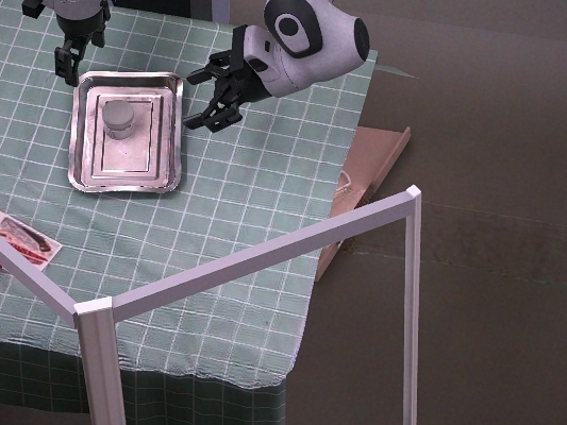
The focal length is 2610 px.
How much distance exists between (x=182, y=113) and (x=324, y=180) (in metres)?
0.278

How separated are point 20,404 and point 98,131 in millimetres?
483

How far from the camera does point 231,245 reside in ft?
13.924

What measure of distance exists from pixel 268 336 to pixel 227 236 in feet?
0.682

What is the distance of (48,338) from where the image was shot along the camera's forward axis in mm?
4135

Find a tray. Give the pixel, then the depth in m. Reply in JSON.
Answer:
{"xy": [156, 94], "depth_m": 4.426}

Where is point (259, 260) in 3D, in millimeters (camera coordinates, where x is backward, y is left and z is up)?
(-3359, 31, -62)

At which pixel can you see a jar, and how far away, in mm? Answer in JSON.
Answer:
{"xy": [111, 132], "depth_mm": 4351}

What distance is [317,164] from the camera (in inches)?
170.89

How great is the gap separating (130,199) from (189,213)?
10.2cm

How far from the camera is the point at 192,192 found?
430.5cm

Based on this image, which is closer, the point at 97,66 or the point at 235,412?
the point at 235,412

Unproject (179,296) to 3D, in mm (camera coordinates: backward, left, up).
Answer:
(-3344, 134, -108)

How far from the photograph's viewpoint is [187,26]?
14.818 ft

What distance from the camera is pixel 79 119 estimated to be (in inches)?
172.44

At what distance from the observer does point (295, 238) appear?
11.037ft

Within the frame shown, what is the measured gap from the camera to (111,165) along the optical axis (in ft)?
14.226

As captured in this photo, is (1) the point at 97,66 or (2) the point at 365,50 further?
(1) the point at 97,66

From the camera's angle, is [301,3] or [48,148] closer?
[301,3]
